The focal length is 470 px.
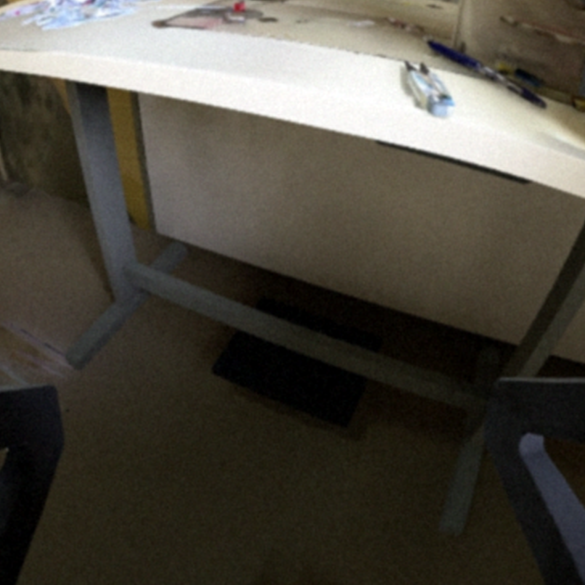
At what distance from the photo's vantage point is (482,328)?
1.178m

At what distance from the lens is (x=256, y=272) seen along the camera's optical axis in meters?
1.317

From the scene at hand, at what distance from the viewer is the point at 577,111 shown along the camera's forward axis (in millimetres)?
350

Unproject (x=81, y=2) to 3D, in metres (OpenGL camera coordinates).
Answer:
(-0.319, 0.431, -0.565)

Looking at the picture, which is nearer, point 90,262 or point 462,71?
point 462,71

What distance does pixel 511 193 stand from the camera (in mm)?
901

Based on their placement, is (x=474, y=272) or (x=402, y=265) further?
(x=402, y=265)

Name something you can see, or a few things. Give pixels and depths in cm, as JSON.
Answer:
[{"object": "blue pen", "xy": [505, 81], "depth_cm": 35.8}]

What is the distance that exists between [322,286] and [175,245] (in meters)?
0.433

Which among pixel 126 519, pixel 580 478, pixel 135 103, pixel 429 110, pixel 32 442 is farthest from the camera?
pixel 135 103

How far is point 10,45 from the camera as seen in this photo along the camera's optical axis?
42.4 cm

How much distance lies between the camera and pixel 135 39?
0.422m

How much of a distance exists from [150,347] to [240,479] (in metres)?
0.400

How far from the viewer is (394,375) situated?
92.5 centimetres

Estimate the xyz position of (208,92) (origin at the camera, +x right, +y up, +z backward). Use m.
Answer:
(-0.069, 0.165, -0.362)

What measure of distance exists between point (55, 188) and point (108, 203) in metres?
0.722

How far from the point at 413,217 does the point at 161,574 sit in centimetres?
90.0

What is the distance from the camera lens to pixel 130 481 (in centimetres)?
87.3
